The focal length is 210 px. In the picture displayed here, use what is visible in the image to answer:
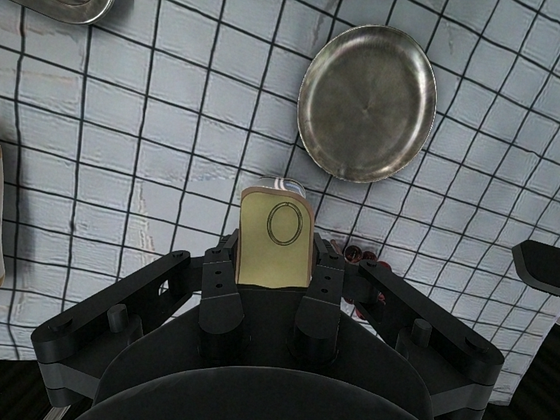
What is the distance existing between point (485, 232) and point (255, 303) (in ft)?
1.07

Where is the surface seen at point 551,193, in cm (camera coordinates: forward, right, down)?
(25.6, 33.8, -2.0)

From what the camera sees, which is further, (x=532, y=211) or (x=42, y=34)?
(x=532, y=211)

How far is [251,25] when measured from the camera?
0.18 meters

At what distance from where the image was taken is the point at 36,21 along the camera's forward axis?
6.39 inches

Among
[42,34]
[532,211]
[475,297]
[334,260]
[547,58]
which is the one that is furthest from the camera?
[475,297]

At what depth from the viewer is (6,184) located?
190 mm

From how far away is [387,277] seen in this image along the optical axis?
0.311 feet

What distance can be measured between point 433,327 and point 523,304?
0.40 meters

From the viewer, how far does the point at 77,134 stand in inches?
7.27

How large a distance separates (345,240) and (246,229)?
6.21 inches

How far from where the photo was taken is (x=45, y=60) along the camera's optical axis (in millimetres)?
169

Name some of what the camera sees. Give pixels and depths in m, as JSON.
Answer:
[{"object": "silver plate", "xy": [364, 109], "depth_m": 0.205}]

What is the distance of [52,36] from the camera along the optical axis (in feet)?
0.54

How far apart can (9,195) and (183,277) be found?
0.23m

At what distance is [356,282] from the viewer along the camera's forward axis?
0.342 ft

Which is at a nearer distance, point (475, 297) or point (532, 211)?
point (532, 211)

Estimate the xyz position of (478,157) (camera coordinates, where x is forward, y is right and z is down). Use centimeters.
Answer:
(23.4, 22.7, -5.9)
